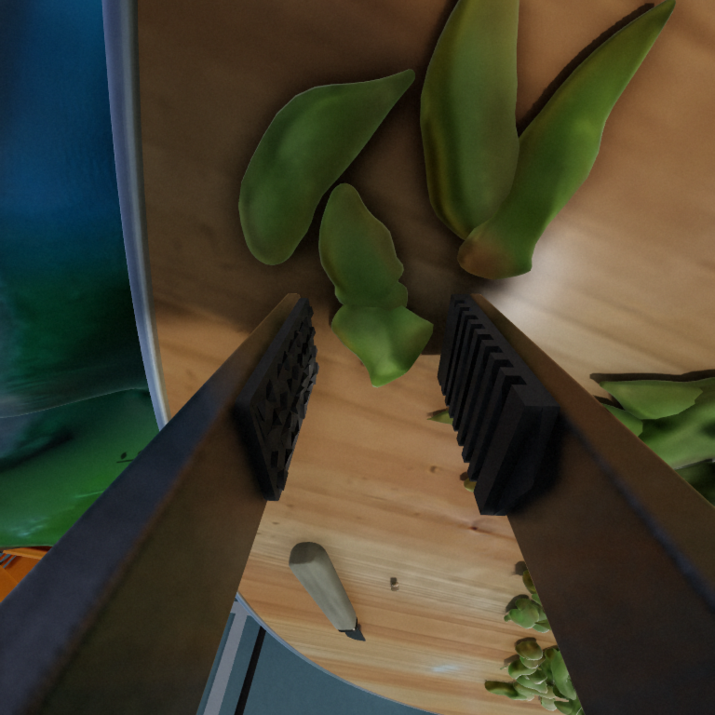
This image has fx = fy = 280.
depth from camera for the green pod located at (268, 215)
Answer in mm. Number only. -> 58
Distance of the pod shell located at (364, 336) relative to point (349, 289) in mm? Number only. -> 14
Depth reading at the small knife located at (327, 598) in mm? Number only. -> 160
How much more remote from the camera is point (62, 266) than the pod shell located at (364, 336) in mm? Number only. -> 44
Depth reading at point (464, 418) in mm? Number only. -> 55
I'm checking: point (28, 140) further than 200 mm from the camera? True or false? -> False.
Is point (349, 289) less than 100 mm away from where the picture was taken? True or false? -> True.
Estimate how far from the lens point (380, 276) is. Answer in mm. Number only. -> 65
